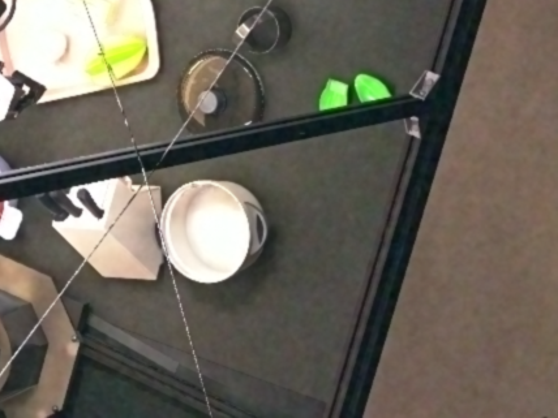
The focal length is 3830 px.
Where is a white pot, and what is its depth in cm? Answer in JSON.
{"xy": [224, 232], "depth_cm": 440.5}
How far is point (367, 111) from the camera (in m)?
4.097
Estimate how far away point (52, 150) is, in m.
4.523
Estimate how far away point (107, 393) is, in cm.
451.1
